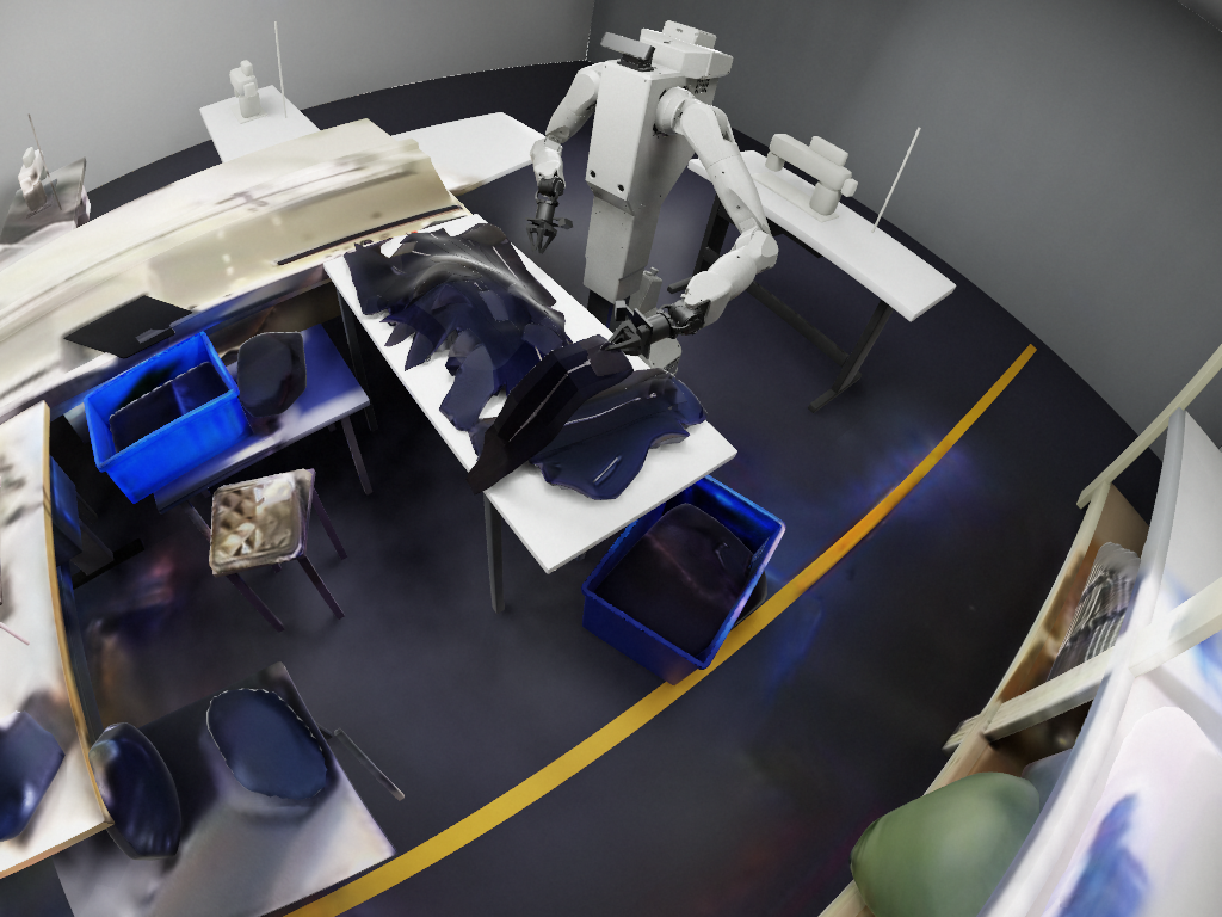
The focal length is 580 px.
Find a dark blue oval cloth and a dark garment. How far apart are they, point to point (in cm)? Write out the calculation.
Dark blue oval cloth: pixel (282, 751), depth ≈ 107.8 cm
Dark garment: pixel (551, 375), depth ≈ 120.6 cm
Gap in the image plane ≈ 106.2 cm
Depth gap = 120.6 − 107.8 = 12.8 cm
Straight-line distance = √(gap in the image plane² + depth gap²) = √(106.2² + 12.8²) = 107.0 cm
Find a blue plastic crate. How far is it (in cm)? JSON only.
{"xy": [187, 437], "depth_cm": 149.4}
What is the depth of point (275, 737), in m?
1.090
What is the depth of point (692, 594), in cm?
191.4
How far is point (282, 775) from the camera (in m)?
1.051
